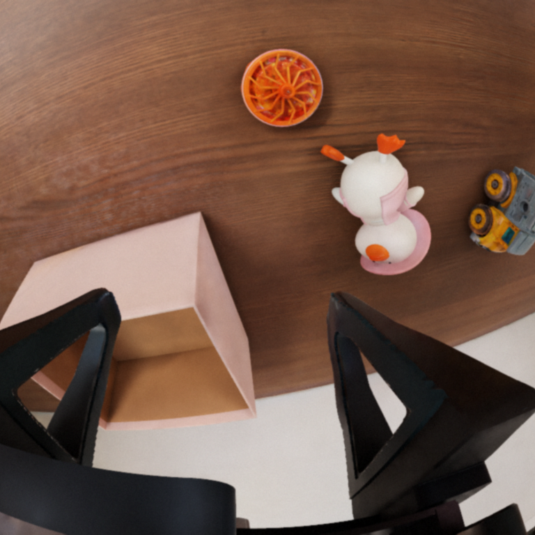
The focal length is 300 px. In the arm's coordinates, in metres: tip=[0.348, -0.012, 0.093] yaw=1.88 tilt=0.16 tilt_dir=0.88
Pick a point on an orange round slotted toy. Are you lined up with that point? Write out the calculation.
Orange round slotted toy: at (276, 85)
Going straight down, the gripper lands at: (216, 162)
Error right in the picture ~ 0.039 m
Error up in the picture ~ 0.062 m
Picture right, in the arm's axes = (cos(yaw), sin(yaw)) = (cos(1.88), sin(1.88)) = (-0.304, 0.953)
Picture up, in the arm's axes = (-sin(yaw), cos(yaw)) = (-0.953, -0.304)
Move = error right * picture right + error up * picture up = 0.039 * (-0.304, 0.953) + 0.062 * (-0.953, -0.304) = (-0.071, 0.018) m
Goal = tip + move = (0.348, -0.012) + (-0.071, 0.018) = (0.277, 0.006) m
Length of the move = sqrt((-0.071)**2 + 0.018**2) = 0.073 m
Lined up (within 0.02 m)? 0.073 >= 0.02, so no
